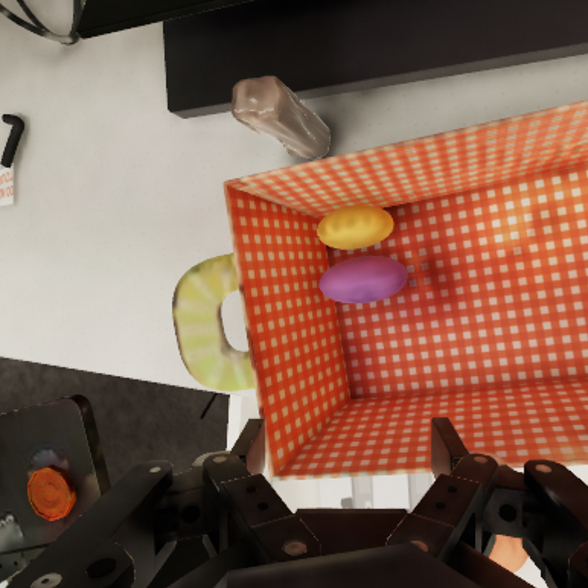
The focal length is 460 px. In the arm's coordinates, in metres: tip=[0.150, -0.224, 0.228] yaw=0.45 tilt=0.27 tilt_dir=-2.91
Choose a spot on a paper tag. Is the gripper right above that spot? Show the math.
Paper tag: pixel (3, 194)
Spot straight below the gripper: (400, 367)
Gap right in the picture ≈ -0.384 m
Gap up in the picture ≈ 0.147 m
Picture right, in the arm's axes = (cos(yaw), sin(yaw)) = (cos(0.45), sin(0.45)) = (0.900, 0.435)
Picture up, in the arm's axes = (-sin(yaw), cos(yaw)) = (-0.435, 0.900)
Move = gap right × picture right + gap up × picture up = -0.384 × (0.900, 0.435) + 0.147 × (-0.435, 0.900) = (-0.410, -0.035) m
New position = tip + move = (0.150, -0.224) + (-0.410, -0.035) = (-0.260, -0.259) m
Distance to move = √((-0.410)² + (-0.035)²) = 0.411 m
Lined up (within 0.02 m)? 0.411 ≥ 0.02, so no
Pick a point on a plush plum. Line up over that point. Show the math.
Plush plum: pixel (373, 287)
Spot straight below the gripper: (400, 367)
Gap right in the picture ≈ -0.011 m
Gap up in the picture ≈ 0.062 m
Picture right, in the arm's axes = (cos(yaw), sin(yaw)) = (cos(0.45), sin(0.45)) = (0.900, 0.435)
Picture up, in the arm's axes = (-sin(yaw), cos(yaw)) = (-0.435, 0.900)
Move = gap right × picture right + gap up × picture up = -0.011 × (0.900, 0.435) + 0.062 × (-0.435, 0.900) = (-0.037, 0.051) m
New position = tip + move = (0.150, -0.224) + (-0.037, 0.051) = (0.113, -0.173) m
Distance to move = √((-0.037)² + 0.051²) = 0.063 m
Lined up before moving (within 0.02 m)? 0.063 ≥ 0.02, so no
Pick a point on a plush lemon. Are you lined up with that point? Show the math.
Plush lemon: pixel (345, 233)
Spot straight below the gripper: (400, 367)
Gap right in the picture ≈ -0.031 m
Gap up in the picture ≈ 0.097 m
Picture right, in the arm's axes = (cos(yaw), sin(yaw)) = (cos(0.45), sin(0.45)) = (0.900, 0.435)
Picture up, in the arm's axes = (-sin(yaw), cos(yaw)) = (-0.435, 0.900)
Move = gap right × picture right + gap up × picture up = -0.031 × (0.900, 0.435) + 0.097 × (-0.435, 0.900) = (-0.070, 0.074) m
New position = tip + move = (0.150, -0.224) + (-0.070, 0.074) = (0.080, -0.150) m
Distance to move = √((-0.070)² + 0.074²) = 0.102 m
Lined up (within 0.02 m)? 0.102 ≥ 0.02, so no
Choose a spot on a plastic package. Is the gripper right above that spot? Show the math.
Plastic package: pixel (303, 137)
Spot straight below the gripper: (400, 367)
Gap right in the picture ≈ -0.059 m
Gap up in the picture ≈ 0.162 m
Picture right, in the arm's axes = (cos(yaw), sin(yaw)) = (cos(0.45), sin(0.45)) = (0.900, 0.435)
Picture up, in the arm's axes = (-sin(yaw), cos(yaw)) = (-0.435, 0.900)
Move = gap right × picture right + gap up × picture up = -0.059 × (0.900, 0.435) + 0.162 × (-0.435, 0.900) = (-0.124, 0.120) m
New position = tip + move = (0.150, -0.224) + (-0.124, 0.120) = (0.026, -0.104) m
Distance to move = √((-0.124)² + 0.120²) = 0.173 m
Lined up (within 0.02 m)? 0.173 ≥ 0.02, so no
